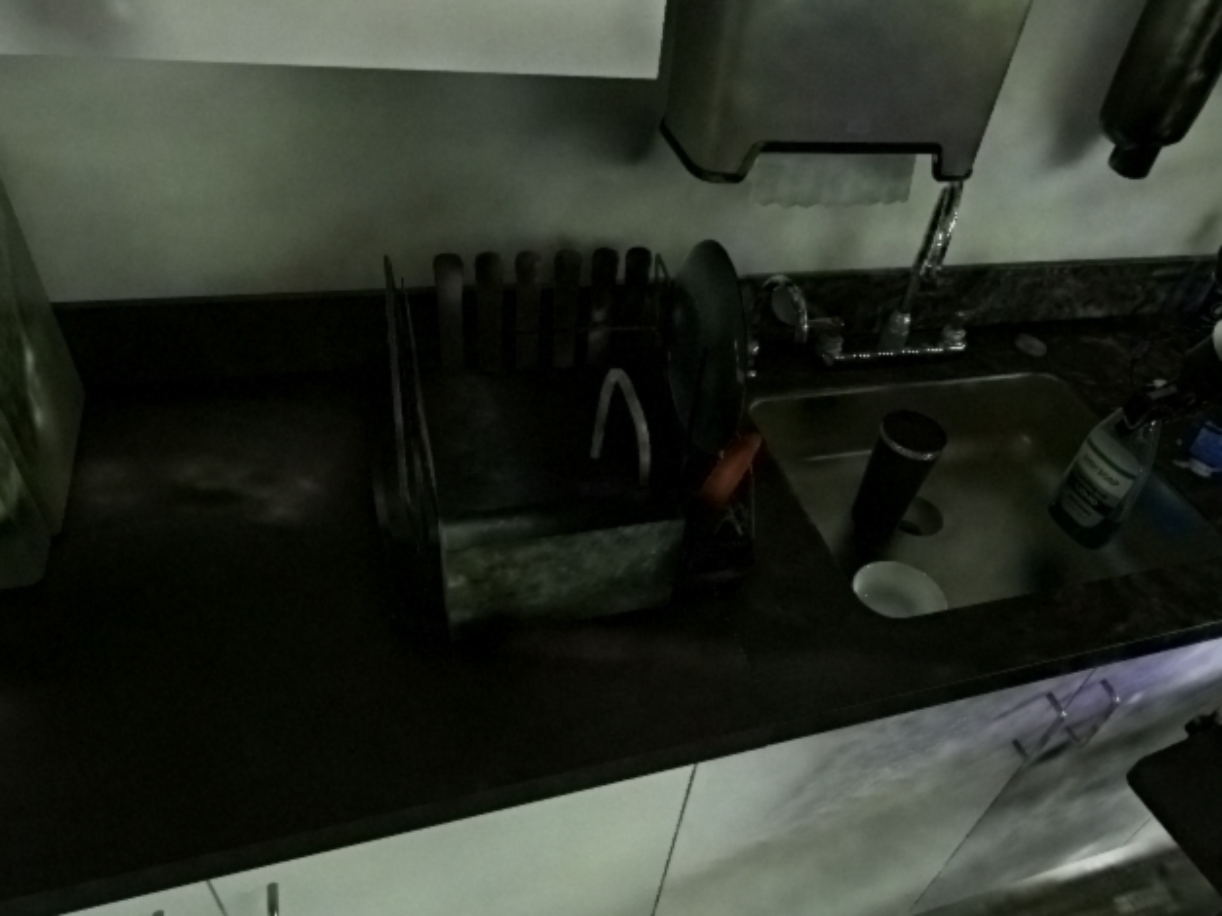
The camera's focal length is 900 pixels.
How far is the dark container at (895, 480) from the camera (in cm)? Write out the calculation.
Real size ≈ 17.5 cm
Edges: (865, 530), (922, 415)
Size in the image = √((922 - 865)² + (530 - 415)²) = 128 px
Distance from the camera = focal length · real size / size in the image = 900 · 17.5 / 128 = 123.0 cm
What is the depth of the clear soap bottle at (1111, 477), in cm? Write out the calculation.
Real size ≈ 9.4 cm
Edges: (1074, 459), (1139, 492)
Size in the image = √((1139 - 1074)² + (492 - 459)²) = 73 px
Distance from the camera = focal length · real size / size in the image = 900 · 9.4 / 73 = 115.9 cm
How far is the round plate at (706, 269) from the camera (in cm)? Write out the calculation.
Real size ≈ 20.6 cm
Edges: (707, 240), (707, 454)
Size in the image = 454 - 240 = 214 px
Distance from the camera = focal length · real size / size in the image = 900 · 20.6 / 214 = 86.6 cm
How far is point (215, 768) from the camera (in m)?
0.72
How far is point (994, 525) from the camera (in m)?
1.31
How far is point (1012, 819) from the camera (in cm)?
131.6
